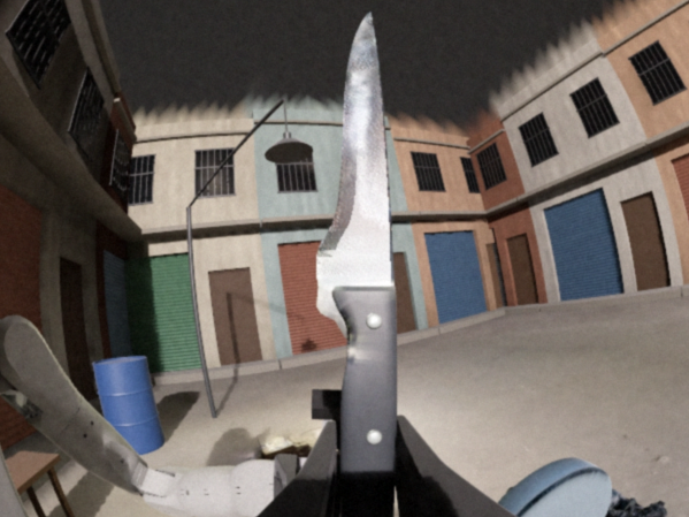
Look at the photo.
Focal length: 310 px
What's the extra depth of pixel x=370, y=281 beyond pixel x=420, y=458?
Around 0.041 metres deeper.
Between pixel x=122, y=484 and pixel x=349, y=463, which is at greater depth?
Pixel x=122, y=484 is more distant.
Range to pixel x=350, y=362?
Depth: 0.099 metres.
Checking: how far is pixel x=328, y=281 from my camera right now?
I'd say 0.110 metres.
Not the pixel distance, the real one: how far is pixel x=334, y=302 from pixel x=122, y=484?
That's roughly 0.654 metres.
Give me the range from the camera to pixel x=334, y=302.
About 0.108 metres from the camera.
